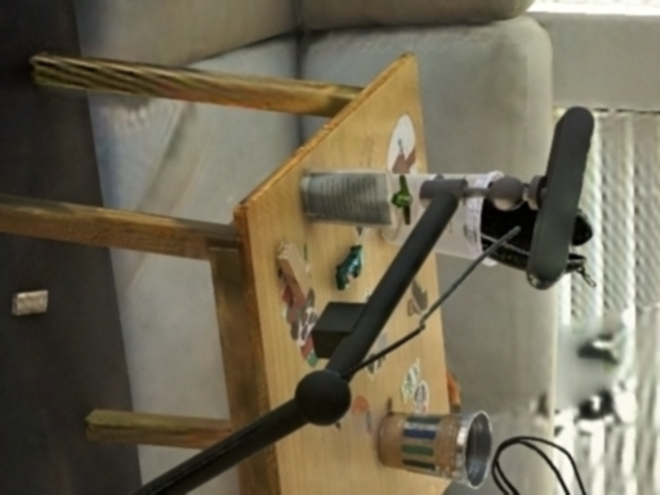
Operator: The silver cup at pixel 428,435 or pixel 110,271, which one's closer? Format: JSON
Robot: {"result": "silver cup at pixel 428,435"}
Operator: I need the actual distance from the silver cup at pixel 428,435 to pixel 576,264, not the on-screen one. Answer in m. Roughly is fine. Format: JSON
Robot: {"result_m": 0.3}
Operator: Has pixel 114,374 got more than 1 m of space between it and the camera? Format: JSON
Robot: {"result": true}
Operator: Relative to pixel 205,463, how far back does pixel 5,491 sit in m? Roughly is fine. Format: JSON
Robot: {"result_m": 1.2}
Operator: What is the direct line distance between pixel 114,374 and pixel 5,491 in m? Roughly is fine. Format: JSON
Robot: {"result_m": 0.3}
